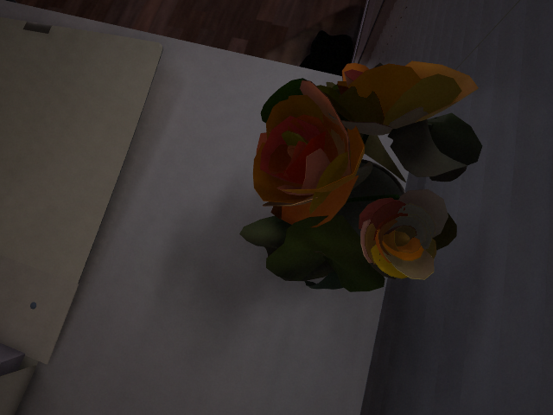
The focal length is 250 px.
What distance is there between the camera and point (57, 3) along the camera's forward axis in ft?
4.152

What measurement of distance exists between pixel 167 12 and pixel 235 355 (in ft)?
5.327

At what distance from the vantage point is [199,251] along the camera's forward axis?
222 mm

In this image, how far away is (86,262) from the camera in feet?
0.716

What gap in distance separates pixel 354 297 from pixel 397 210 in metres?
0.133

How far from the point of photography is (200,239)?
0.224m

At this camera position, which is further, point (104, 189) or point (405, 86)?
point (104, 189)

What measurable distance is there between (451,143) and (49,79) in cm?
36.4

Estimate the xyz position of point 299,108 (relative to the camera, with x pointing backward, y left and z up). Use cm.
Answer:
(-12.1, -1.1, 4.8)

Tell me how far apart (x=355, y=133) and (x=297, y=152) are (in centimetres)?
2.4

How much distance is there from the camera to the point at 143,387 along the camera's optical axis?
0.197 meters

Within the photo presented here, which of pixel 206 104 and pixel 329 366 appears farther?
pixel 206 104

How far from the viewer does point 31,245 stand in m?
0.213

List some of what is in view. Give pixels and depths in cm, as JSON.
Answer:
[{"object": "orange flowers", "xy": [336, 200], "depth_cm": 11.5}]

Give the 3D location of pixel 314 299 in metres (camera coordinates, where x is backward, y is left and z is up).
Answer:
(-0.214, -0.031, -0.078)

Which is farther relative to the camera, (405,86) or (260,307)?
(260,307)

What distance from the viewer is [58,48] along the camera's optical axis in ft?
0.837

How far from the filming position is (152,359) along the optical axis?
0.661 ft
